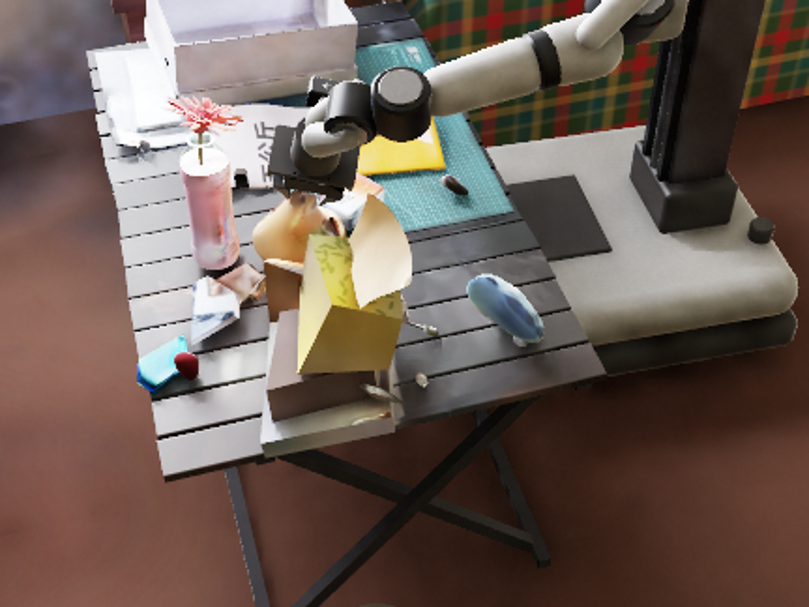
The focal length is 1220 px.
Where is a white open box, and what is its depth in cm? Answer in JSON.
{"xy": [221, 49], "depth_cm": 174.9}
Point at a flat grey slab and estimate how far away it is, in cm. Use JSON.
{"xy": [349, 420], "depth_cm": 136.9}
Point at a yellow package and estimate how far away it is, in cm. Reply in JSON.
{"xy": [369, 304], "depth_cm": 131.6}
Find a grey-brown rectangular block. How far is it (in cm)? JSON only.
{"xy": [294, 396], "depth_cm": 134.8}
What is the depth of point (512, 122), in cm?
244.4
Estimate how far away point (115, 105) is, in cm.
183.3
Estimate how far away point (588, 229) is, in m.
2.037
